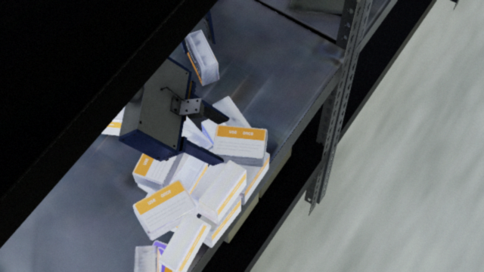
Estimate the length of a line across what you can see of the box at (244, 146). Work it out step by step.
True span ≈ 8.8 cm
Endpoints: (213, 143), (266, 148)
Apparent span = sqrt((266 - 213)^2 + (148 - 143)^2) = 53 px
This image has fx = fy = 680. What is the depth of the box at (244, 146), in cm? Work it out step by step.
Distance = focal length * true span / apparent span = 680 * 8.8 / 53 = 112.9 cm
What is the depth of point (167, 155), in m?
1.04
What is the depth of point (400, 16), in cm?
188.1
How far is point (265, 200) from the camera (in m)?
1.61
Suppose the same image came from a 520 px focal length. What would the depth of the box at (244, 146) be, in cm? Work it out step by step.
Distance = focal length * true span / apparent span = 520 * 8.8 / 53 = 86.3 cm
